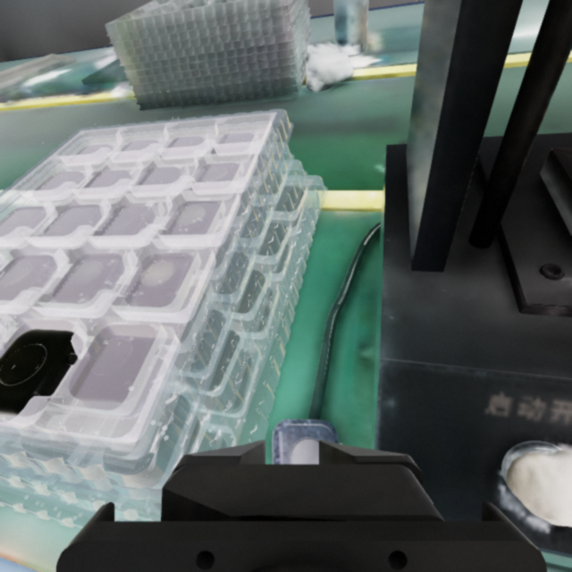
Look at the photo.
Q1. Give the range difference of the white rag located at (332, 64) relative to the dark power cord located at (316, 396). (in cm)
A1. 39.5 cm

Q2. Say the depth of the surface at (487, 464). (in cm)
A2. 13.2 cm

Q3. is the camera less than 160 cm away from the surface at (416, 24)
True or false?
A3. True

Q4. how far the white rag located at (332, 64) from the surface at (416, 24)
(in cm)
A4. 33.5 cm

